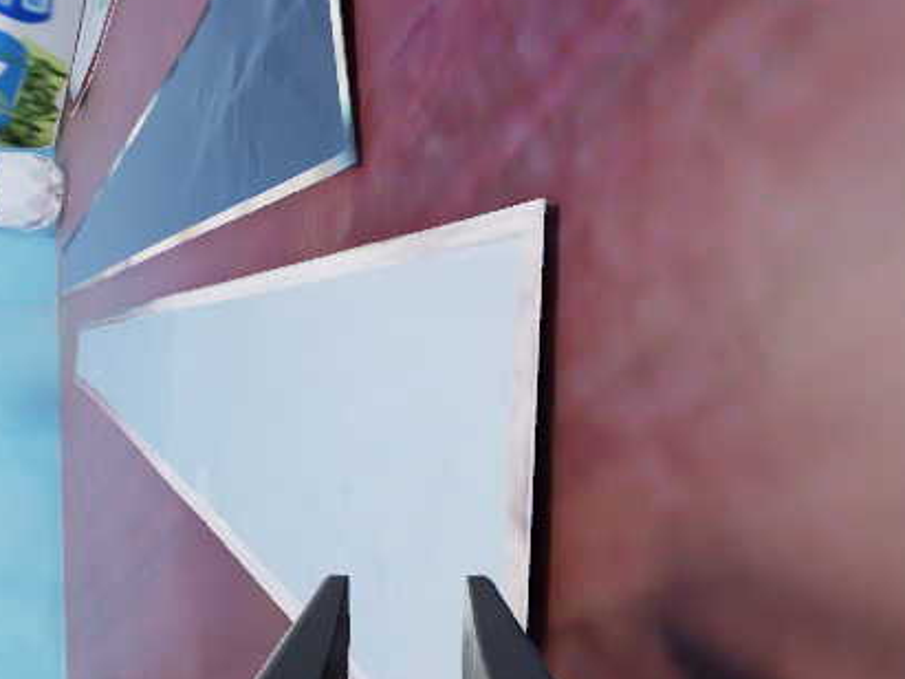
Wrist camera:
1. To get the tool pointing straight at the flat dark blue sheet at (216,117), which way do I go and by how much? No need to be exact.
Move the gripper 8cm to the left and 3cm up.
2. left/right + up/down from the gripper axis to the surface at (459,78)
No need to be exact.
Move 1cm to the right and 6cm up to align with the surface at (459,78).
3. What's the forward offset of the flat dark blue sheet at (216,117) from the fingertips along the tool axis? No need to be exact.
22cm in the pointing direction.
